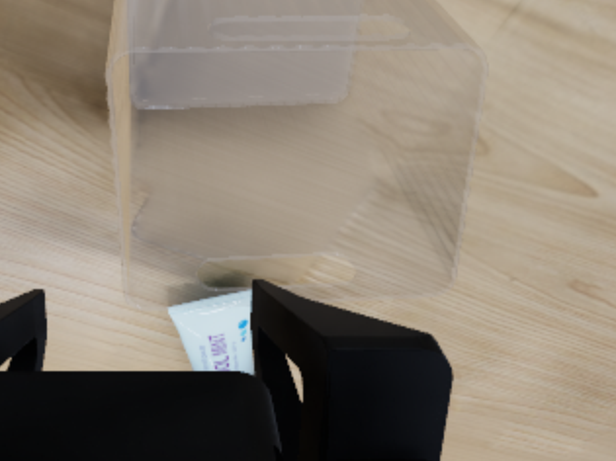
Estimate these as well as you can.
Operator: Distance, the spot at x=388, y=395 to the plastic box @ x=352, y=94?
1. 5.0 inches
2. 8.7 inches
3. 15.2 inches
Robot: 2. 8.7 inches
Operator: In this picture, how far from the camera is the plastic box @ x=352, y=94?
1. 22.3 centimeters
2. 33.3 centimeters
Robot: 2. 33.3 centimeters
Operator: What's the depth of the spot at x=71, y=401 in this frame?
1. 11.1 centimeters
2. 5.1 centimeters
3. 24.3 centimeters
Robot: 1. 11.1 centimeters
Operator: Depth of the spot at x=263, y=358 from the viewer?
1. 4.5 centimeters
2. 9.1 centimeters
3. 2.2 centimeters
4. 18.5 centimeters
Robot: 4. 18.5 centimeters
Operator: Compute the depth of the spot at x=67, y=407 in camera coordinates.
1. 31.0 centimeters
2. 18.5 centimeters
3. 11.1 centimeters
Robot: 3. 11.1 centimeters
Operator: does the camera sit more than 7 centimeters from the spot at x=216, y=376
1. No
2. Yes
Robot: 2. Yes
